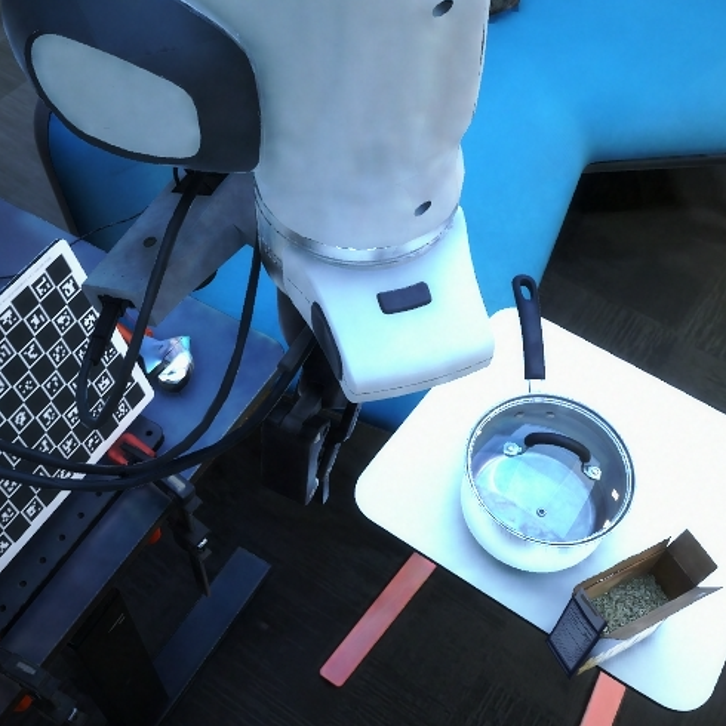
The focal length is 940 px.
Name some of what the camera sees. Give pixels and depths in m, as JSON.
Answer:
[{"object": "clear glass pot lid", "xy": [547, 497], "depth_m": 0.923}, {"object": "orzo pasta box", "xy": [691, 562], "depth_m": 0.860}, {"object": "saucepan", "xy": [508, 544], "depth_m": 0.945}]

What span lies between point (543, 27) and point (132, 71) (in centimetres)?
163.0

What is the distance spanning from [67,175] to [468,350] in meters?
0.95

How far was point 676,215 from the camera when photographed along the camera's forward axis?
2.17 meters

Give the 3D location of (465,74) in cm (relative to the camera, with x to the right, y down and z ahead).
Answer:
(3.5, -9.8, 31.9)

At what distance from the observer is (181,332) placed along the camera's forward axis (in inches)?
38.70

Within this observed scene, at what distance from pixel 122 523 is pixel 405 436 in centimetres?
35.5

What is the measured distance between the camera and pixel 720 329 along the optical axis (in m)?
1.98

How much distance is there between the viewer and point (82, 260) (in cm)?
103.3

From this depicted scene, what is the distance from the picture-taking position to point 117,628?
1.11 m

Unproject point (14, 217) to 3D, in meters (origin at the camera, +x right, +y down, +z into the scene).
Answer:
(-0.398, -0.167, 1.065)

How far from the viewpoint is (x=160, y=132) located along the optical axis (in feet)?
1.10

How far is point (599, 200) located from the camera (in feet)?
7.16

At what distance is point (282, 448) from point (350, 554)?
123.7cm

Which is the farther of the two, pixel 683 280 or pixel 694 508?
pixel 683 280

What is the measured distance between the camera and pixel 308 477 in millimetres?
467

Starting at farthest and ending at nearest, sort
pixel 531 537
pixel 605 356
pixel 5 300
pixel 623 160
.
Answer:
1. pixel 623 160
2. pixel 605 356
3. pixel 531 537
4. pixel 5 300

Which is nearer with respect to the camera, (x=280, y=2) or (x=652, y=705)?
(x=280, y=2)
